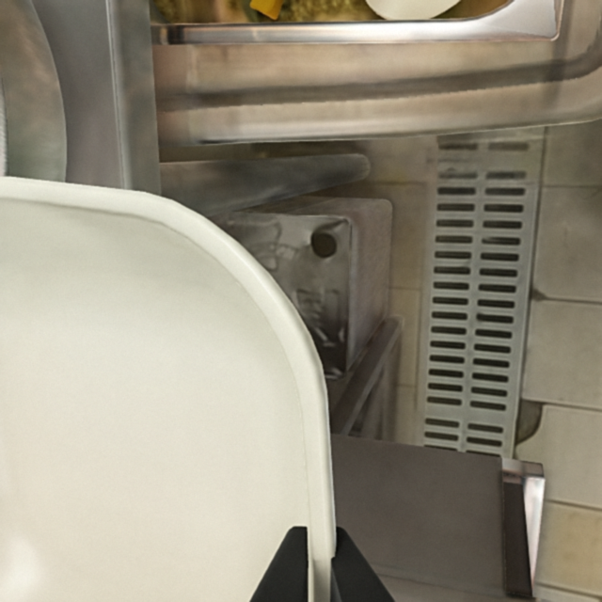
The spot at (171,223) — depth, in inches? Digits only.
3.5
Does the spot at (2,52) sit beyond the 5 inches mark from the camera?
yes
Given 14 inches, is the spot at (376,485) nearer the camera than that?
no
